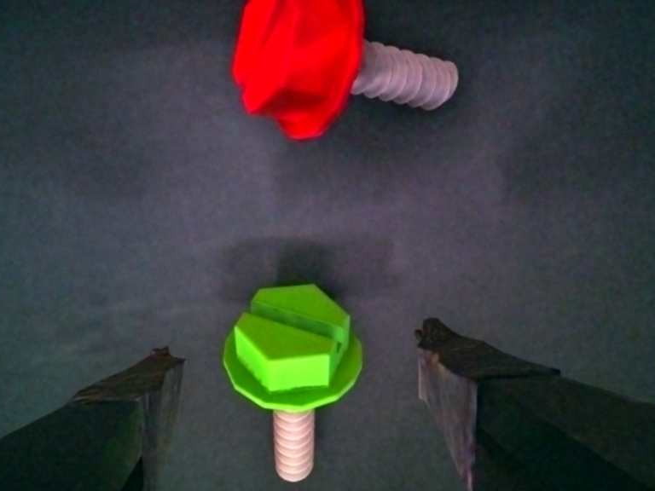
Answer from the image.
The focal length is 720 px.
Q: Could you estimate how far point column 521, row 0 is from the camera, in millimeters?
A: about 163 mm
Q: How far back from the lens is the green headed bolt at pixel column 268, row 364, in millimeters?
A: about 160 mm
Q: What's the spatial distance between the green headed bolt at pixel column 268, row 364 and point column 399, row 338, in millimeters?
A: about 51 mm
